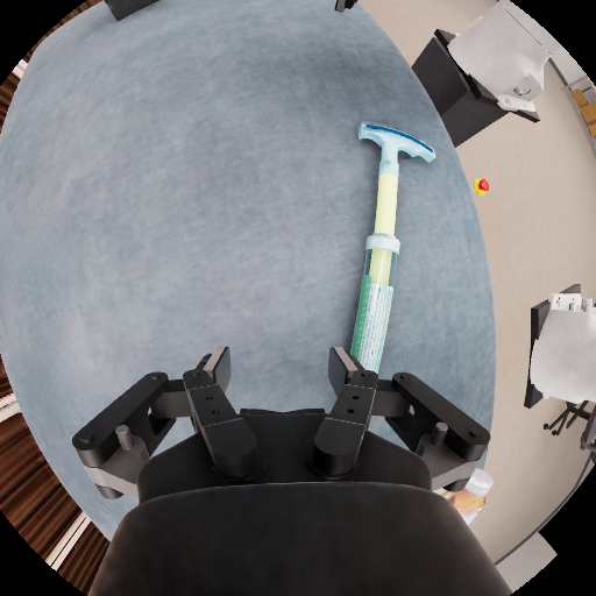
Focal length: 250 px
Query: Camera distance of the light green tube at (375, 314) (m)? Roughly is fine.
Result: 0.20
Query: Camera distance of the surface at (305, 453) (m)? Roughly is fine.
Result: 0.06
Query: Camera distance of the surface at (390, 192) (m)? Roughly is fine.
Result: 0.20
